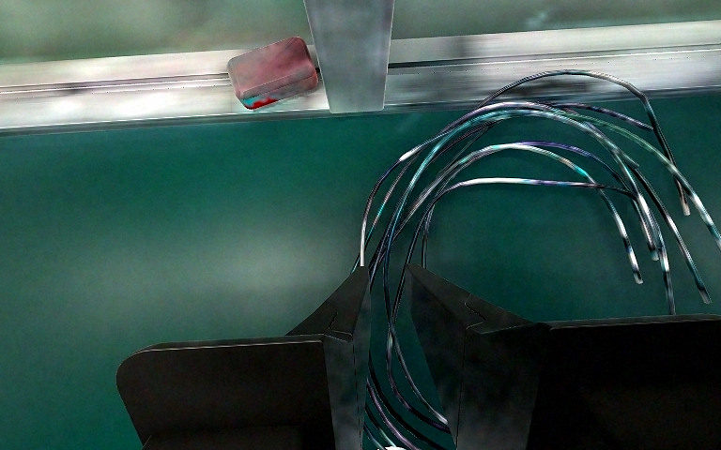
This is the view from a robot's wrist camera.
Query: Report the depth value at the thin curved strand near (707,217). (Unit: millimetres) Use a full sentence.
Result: Along the camera's viewing axis, the thin curved strand near (707,217) is 117 millimetres out.
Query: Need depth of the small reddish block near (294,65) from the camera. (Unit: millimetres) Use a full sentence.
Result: The camera sees the small reddish block near (294,65) at a depth of 131 millimetres.
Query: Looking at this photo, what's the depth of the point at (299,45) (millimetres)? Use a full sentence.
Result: The camera is separated from the point at (299,45) by 133 millimetres.
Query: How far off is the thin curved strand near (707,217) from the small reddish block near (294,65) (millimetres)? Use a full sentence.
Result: The distance separating the small reddish block near (294,65) and the thin curved strand near (707,217) is roughly 194 millimetres.
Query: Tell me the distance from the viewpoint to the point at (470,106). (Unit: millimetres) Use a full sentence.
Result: From where the picture was taken, the point at (470,106) is about 146 millimetres away.
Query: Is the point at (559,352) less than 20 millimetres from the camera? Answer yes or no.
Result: No
